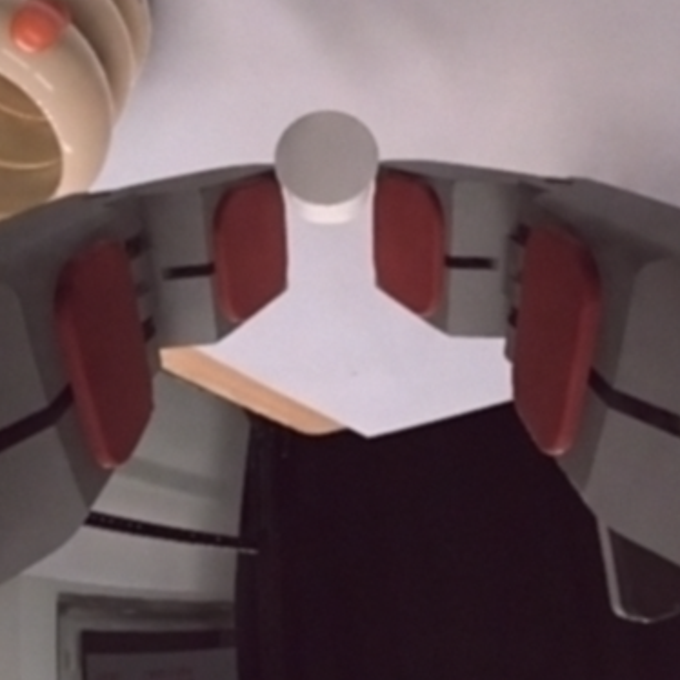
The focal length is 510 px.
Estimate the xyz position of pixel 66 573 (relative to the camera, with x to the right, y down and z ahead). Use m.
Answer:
(-0.751, 0.654, 1.181)

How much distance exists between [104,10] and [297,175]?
0.11 m

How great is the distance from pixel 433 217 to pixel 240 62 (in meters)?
0.18

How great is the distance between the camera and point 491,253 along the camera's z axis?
3.99 inches

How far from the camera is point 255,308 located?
12.0 centimetres

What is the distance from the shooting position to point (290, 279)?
1.281 feet

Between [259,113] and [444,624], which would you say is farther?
[444,624]

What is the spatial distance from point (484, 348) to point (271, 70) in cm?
37.5

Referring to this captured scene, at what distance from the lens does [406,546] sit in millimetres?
1664

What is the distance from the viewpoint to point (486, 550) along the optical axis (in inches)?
59.68

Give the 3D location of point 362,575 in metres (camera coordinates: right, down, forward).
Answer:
(0.076, 0.834, 1.688)

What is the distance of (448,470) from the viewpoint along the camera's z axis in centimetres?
169.7

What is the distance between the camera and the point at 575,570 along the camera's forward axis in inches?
52.45

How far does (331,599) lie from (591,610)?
2.968 feet

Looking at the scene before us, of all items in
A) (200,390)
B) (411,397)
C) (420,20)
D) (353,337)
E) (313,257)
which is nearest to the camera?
(420,20)

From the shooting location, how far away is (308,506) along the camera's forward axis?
1892 mm

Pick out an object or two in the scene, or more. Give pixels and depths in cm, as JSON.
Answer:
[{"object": "cream pen holder cup", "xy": [35, 11], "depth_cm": 10.9}]

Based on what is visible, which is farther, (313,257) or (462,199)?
(313,257)
